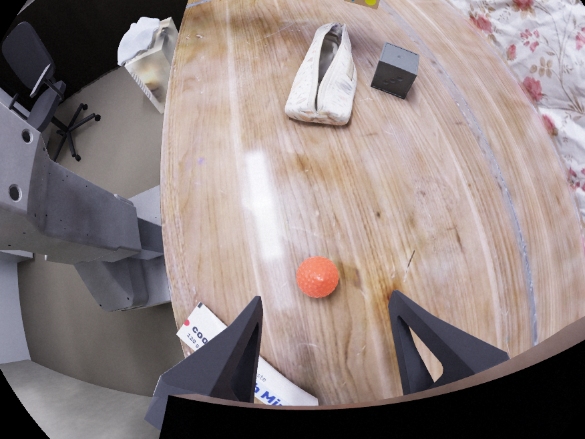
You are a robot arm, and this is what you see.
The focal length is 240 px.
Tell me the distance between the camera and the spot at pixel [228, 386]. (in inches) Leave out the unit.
2.7
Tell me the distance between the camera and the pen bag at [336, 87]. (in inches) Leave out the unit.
10.3
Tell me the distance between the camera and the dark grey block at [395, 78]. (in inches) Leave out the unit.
10.1
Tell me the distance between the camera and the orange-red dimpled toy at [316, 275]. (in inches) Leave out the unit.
7.5
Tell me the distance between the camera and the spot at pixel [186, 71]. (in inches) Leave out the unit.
12.4
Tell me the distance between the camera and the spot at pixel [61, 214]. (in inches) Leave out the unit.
14.2
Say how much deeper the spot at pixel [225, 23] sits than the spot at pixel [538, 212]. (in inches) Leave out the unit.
4.2
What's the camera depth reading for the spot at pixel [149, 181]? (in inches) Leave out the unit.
48.3
